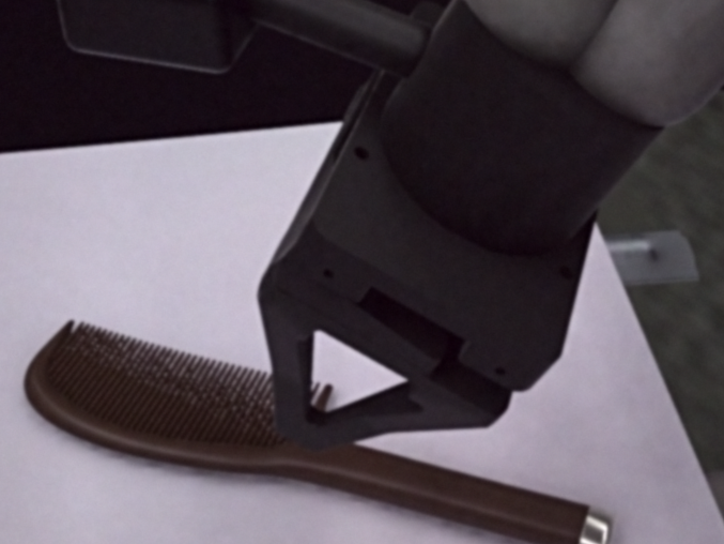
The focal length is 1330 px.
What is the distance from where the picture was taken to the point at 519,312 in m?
0.30

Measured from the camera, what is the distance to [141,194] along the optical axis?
1.837ft

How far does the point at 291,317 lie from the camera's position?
1.040 ft

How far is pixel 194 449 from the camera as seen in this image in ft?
1.47

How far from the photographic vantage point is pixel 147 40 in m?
0.31

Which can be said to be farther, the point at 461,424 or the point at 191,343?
the point at 191,343

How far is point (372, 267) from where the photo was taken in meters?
0.29

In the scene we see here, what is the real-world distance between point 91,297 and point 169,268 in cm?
3.2

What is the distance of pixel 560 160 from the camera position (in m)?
0.29

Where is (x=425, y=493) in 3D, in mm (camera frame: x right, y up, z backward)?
(21, -72, -433)

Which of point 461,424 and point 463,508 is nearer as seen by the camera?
point 461,424

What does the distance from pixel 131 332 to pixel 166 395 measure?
0.04 meters

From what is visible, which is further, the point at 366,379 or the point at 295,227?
the point at 366,379

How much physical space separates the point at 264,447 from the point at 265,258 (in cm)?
10.0

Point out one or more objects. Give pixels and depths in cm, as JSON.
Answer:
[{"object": "brown comb", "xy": [159, 429], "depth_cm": 45.8}]

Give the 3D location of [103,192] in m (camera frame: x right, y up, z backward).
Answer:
(-0.108, 0.033, -0.561)

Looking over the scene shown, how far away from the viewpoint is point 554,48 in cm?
27.9

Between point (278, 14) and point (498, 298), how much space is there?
8.3 cm
